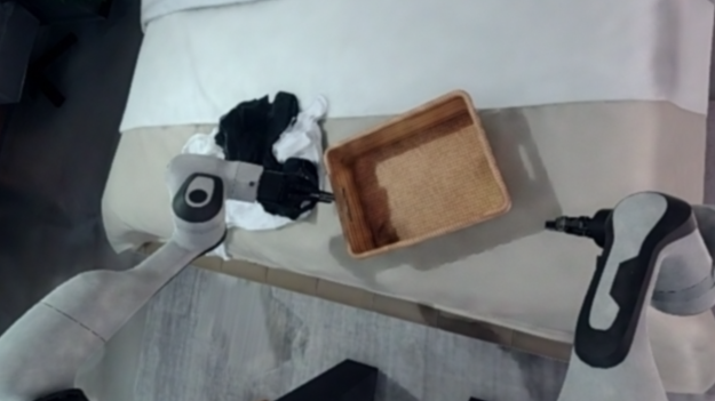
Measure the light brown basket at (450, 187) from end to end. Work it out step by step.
True size ~ 39.6 cm
Opposite edges: (336, 207), (489, 147)
Size in the image = sqrt((489 - 336)**2 + (207 - 147)**2) = 164 px
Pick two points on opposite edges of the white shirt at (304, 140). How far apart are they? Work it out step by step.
True size ~ 13.5 cm
Opposite edges: (277, 140), (321, 141)
Size in the image = sqrt((321 - 277)**2 + (141 - 140)**2) = 44 px
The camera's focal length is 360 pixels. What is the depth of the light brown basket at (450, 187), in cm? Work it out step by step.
Depth = focal length * true size / size in the image = 360 * 39.6 / 164 = 86.9 cm
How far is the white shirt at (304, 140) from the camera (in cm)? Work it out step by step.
Depth = focal length * true size / size in the image = 360 * 13.5 / 44 = 110.5 cm
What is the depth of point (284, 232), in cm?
108.7
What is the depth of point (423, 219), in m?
0.928
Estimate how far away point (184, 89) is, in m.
1.281
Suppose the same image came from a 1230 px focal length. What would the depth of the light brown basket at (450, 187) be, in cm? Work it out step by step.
Depth = focal length * true size / size in the image = 1230 * 39.6 / 164 = 297.0 cm
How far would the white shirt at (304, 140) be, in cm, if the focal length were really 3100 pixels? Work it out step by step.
Depth = focal length * true size / size in the image = 3100 * 13.5 / 44 = 951.1 cm
